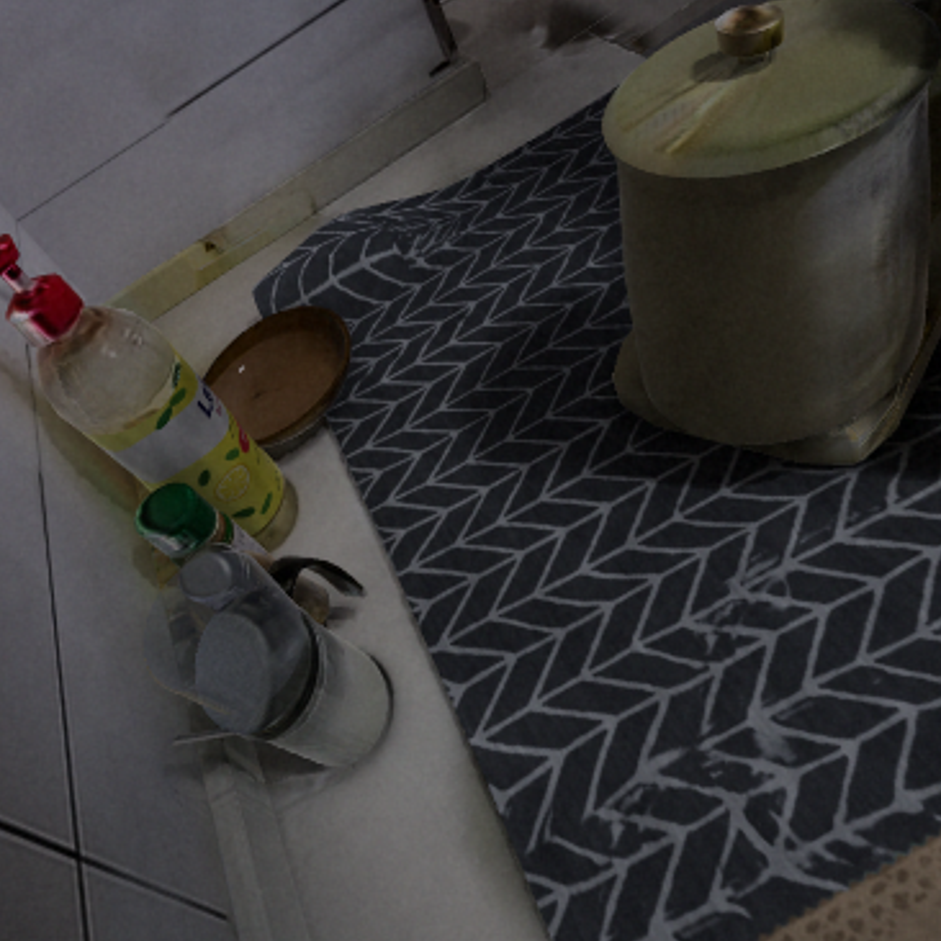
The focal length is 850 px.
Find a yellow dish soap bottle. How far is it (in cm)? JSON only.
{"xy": [137, 389], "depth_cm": 47.9}
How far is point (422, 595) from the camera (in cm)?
50.8
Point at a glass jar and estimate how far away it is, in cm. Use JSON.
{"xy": [350, 710], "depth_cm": 44.1}
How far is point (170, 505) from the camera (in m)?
0.501
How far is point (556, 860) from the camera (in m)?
0.389
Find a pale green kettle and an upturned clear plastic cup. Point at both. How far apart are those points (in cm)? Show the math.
Pale green kettle: at (741, 170), depth ≈ 32.8 cm
Upturned clear plastic cup: at (240, 649), depth ≈ 38.5 cm
Gap across the image ≈ 28.5 cm
Depth gap = 38.5 − 32.8 = 5.7 cm
Straight-line distance = √(gap across the image² + depth gap²) = √(28.5² + 5.7²) = 29.1 cm
